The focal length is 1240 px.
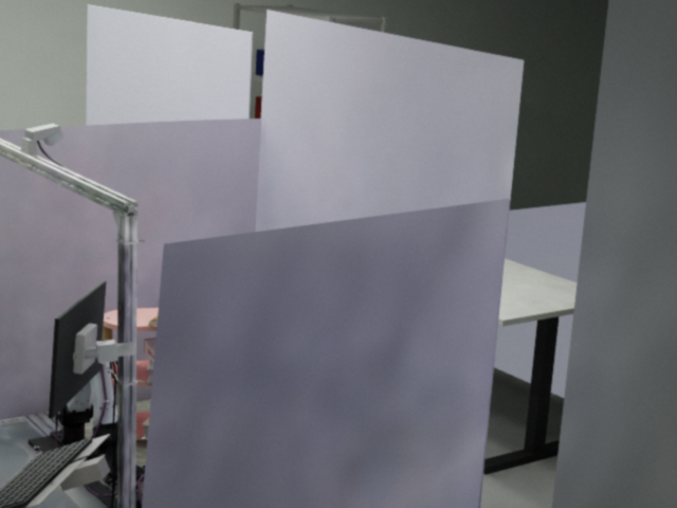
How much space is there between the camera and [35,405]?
12.474ft

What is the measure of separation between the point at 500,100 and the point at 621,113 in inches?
12.17

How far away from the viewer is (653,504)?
3.583m

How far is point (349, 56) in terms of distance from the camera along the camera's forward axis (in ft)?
11.773

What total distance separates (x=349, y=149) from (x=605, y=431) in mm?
1076

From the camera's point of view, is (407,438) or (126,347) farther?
(407,438)

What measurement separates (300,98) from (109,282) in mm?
827

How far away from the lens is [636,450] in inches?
136.71

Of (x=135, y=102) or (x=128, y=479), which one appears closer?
(x=128, y=479)

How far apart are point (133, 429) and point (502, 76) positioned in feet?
4.069

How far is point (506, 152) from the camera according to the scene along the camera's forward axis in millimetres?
3065

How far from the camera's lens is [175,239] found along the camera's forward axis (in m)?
3.962

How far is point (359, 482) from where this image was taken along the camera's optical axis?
9.832 ft

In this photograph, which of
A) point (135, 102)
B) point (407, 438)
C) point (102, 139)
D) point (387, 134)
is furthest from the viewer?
point (135, 102)

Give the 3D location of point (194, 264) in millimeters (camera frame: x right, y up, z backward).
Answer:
(-290, -20, -2483)

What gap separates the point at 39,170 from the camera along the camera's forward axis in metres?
2.845

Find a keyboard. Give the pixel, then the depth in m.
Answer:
(5,496), 2.513 m

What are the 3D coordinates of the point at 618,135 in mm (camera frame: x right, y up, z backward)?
(700, 295, -3117)
